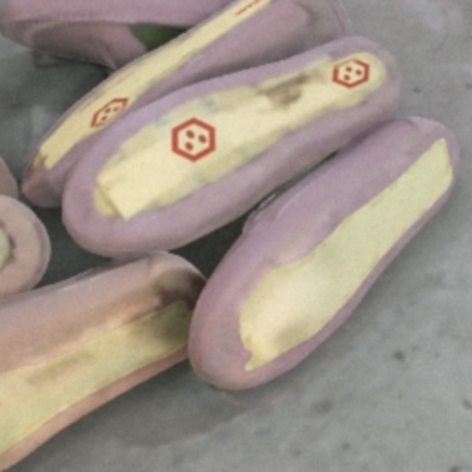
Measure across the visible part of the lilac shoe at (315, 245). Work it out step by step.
Physical size ~ 8.8 cm
Endpoints: (264, 202), (367, 289)
Size in the image = sqrt((367 - 264)**2 + (289 - 202)**2) = 135 px
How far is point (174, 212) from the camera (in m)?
0.839
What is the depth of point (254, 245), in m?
0.810
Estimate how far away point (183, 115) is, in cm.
86.4
